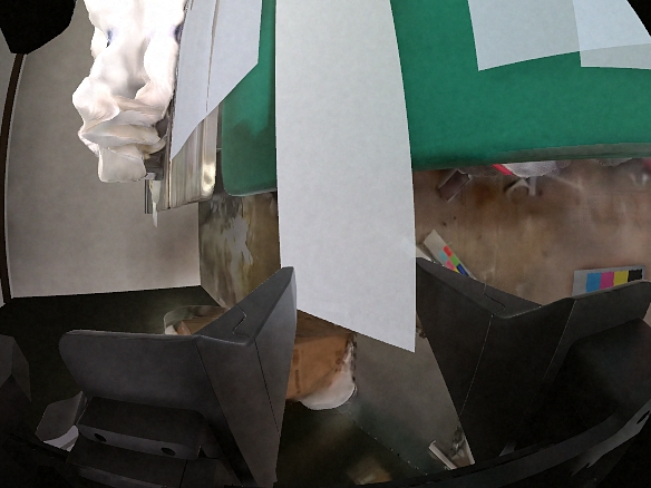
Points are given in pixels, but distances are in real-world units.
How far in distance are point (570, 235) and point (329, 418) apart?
1.365m

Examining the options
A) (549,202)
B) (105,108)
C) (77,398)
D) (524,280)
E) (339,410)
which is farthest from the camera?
(339,410)

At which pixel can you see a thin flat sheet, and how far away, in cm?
[337, 255], 13.0 cm

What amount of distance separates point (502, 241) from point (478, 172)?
8.07 inches

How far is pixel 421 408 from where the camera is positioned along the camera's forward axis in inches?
41.28

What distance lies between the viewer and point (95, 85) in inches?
20.11

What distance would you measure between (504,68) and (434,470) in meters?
1.336

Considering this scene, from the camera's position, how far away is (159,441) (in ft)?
0.123

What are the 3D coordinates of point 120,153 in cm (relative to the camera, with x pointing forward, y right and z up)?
(60.6, -46.1, 20.5)

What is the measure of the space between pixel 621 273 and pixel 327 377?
47.91 inches

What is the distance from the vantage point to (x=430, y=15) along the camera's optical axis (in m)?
0.081

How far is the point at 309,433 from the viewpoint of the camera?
1345mm

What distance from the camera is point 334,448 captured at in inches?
48.77

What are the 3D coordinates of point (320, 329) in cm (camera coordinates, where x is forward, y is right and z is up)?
(155.0, -2.4, -42.0)

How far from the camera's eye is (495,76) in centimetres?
6.8

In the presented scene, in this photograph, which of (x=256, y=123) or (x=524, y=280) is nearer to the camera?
(x=256, y=123)

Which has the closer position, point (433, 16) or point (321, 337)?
point (433, 16)

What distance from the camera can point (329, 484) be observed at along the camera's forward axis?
1012 mm
